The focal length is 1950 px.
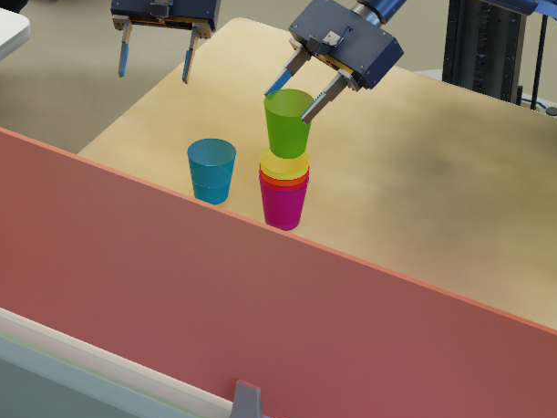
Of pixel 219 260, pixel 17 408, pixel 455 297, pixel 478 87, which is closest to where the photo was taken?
pixel 455 297

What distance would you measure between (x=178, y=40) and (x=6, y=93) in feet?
1.53

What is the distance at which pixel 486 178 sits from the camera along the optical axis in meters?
3.08

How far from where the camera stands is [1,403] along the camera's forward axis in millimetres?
2723

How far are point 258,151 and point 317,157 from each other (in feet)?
0.31

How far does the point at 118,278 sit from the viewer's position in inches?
98.84

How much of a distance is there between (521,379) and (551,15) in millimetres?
888

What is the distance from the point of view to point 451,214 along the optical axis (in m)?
3.00

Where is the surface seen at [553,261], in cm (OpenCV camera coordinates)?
(40.9, 7.8, 291.1)

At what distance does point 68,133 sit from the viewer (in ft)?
14.55

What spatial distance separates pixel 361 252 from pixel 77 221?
0.57 metres

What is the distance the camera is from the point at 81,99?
4.55 metres

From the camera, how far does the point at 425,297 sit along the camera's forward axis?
7.408 ft

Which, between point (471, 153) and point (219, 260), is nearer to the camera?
point (219, 260)

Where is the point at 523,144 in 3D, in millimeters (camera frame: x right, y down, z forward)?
(395, -103, 3156)

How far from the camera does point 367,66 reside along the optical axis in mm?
2792

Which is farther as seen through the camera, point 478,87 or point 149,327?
point 478,87
